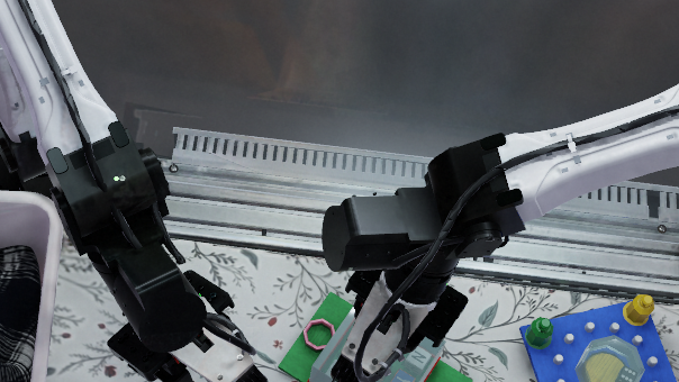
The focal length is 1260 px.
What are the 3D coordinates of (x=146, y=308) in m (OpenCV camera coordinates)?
(-0.147, 0.090, 0.965)

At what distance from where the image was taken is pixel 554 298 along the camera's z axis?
4.467 feet

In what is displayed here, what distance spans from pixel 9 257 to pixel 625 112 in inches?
24.05

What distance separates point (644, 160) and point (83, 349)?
0.612m

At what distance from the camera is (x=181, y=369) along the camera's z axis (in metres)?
1.093

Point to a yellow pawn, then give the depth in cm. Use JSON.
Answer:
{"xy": [634, 314], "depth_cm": 130.9}

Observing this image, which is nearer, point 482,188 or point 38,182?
point 482,188

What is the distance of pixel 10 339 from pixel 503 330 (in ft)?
1.661

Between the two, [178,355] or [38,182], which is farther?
[38,182]

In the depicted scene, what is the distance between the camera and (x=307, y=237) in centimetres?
137.9

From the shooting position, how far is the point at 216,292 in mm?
1115

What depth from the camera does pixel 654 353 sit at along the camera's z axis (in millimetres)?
1310

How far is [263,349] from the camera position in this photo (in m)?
1.310

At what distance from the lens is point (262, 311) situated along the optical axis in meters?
1.329

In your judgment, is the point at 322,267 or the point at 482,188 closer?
the point at 482,188

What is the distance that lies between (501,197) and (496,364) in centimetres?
35.8

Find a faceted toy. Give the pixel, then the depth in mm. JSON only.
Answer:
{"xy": [536, 329], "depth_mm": 1280}

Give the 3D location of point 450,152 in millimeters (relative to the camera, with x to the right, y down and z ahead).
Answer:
(92, -32, 1043)

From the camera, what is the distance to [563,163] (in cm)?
101.2
